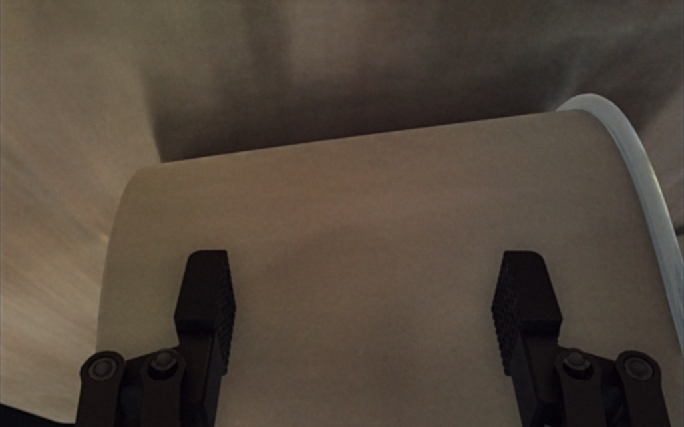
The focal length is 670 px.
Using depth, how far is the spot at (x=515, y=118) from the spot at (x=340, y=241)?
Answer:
6.7cm
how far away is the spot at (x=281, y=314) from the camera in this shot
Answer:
14.8cm
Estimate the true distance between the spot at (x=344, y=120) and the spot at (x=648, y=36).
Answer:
8.8cm
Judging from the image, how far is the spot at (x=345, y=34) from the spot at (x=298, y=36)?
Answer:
1.2cm
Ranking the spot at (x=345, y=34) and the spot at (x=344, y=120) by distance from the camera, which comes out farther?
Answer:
the spot at (x=344, y=120)
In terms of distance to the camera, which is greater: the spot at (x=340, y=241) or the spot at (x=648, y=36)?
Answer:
the spot at (x=648, y=36)
